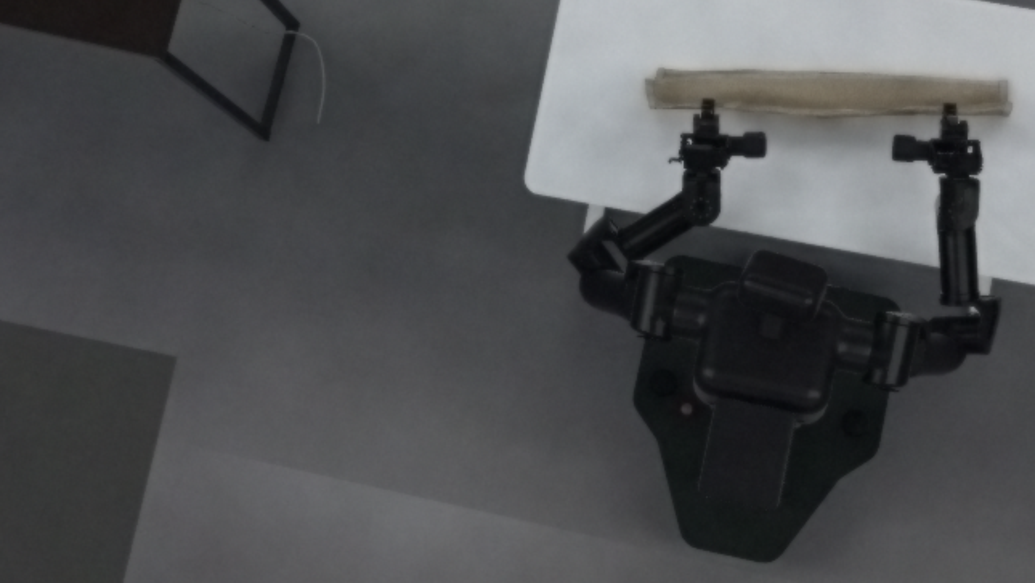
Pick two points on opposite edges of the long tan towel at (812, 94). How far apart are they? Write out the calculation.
Actual size ≈ 79.2 cm
Endpoints: (646, 90), (1007, 100)
Size in the image = √((1007 − 646)² + (100 − 90)²) = 361 px
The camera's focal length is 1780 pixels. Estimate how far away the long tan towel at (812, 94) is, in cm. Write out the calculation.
Depth = focal length × actual size / size in the image = 1780 × 79.2 / 361 = 390.5 cm
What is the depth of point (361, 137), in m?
4.809
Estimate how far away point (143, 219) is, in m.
4.820
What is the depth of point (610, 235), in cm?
362.3
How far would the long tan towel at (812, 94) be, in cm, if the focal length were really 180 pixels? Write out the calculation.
Depth = focal length × actual size / size in the image = 180 × 79.2 / 361 = 39.5 cm
